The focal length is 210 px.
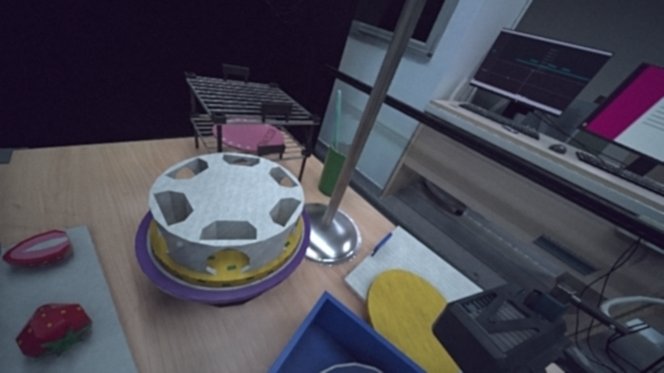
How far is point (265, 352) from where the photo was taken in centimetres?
23.6

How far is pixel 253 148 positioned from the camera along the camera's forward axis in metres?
0.402

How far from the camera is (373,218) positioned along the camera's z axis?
1.538 ft

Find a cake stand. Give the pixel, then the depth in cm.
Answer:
[242,297], 19.6 cm

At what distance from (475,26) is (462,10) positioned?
10.8 centimetres

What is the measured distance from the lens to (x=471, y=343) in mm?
105

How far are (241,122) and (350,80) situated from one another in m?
1.040

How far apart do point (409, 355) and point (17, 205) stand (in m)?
0.541

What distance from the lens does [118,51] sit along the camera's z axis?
101.6 cm

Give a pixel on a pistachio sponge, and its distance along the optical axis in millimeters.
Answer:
(232, 259), 207 millimeters

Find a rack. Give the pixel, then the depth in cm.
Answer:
[273, 109], 33.6 cm

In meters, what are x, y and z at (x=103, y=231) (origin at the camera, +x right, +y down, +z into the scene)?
(-0.308, 0.061, 0.287)

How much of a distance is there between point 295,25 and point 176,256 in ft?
4.835

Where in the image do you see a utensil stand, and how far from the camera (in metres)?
(338, 245), 0.364 metres

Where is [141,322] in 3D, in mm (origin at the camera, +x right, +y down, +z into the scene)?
(-202, 144, 226)

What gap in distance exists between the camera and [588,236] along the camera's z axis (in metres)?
0.928

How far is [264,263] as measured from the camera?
20.8 cm

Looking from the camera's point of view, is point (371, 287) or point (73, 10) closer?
point (371, 287)

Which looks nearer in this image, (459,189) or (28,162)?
(28,162)

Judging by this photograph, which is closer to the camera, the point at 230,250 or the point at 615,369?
the point at 230,250

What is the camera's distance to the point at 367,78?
1492 mm

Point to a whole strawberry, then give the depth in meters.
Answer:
(48, 327), 0.174 meters
